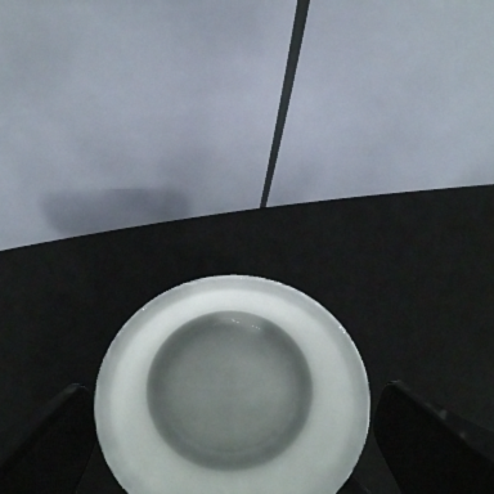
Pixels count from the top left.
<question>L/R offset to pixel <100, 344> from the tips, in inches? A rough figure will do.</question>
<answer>left 3</answer>
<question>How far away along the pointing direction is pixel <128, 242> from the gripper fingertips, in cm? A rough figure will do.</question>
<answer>11</answer>
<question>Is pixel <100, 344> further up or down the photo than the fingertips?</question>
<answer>up</answer>
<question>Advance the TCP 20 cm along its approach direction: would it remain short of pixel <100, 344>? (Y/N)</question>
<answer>N</answer>
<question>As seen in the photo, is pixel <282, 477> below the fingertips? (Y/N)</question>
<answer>Y</answer>
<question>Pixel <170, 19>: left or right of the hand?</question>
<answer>left</answer>
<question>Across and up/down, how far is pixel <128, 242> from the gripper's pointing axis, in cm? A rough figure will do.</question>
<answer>left 6 / up 3</answer>
